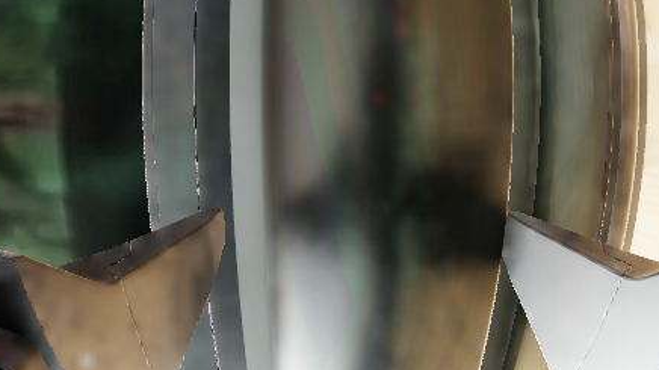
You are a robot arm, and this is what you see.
**What is the full left/right, up/down, forward/back move of the jaws toward the spot at (641,14)?
[A] 13.6 centimetres to the left, 7.5 centimetres up and 4.9 centimetres forward [B] 13.6 centimetres to the left, 7.5 centimetres down and 4.9 centimetres forward [C] 13.6 centimetres to the right, 7.5 centimetres down and 4.9 centimetres forward [D] 13.6 centimetres to the right, 7.5 centimetres up and 4.9 centimetres forward**
D

**Is the spot at (550,74) less than 5 centimetres from where the fingers end?
[A] No [B] Yes**
A

**Alignment to the spot at (293,26), two components please: lateral and vertical.
[A] 2.0 centimetres to the left and 5.7 centimetres down [B] 2.0 centimetres to the right and 5.7 centimetres up [C] 2.0 centimetres to the left and 5.7 centimetres up [D] 2.0 centimetres to the right and 5.7 centimetres down**
C

**How much more must the gripper move forward for its fingers to be level with the spot at (293,26)?**
0.5 centimetres.

